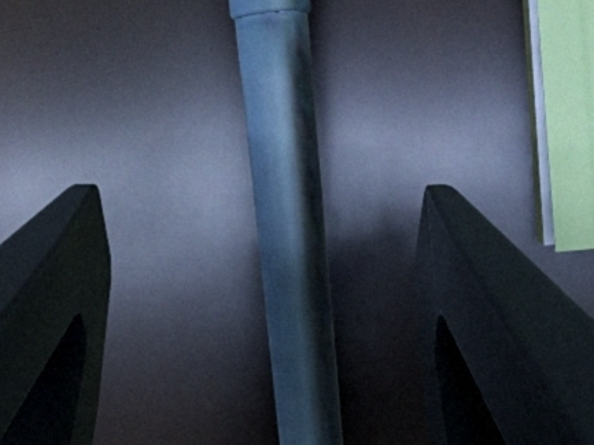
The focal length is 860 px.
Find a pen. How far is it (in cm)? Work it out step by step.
Position in the image: (280, 219)
Edges: (259, 246), (326, 239)
Size in pixels = √((326 - 259)² + (246 - 239)²) = 67 px
Physical size ≈ 1.1 cm
Depth = focal length × physical size / size in pixels = 860 × 1.1 / 67 = 14.1 cm
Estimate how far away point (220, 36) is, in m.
0.152
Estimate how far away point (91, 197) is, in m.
0.094
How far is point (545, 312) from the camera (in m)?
0.068
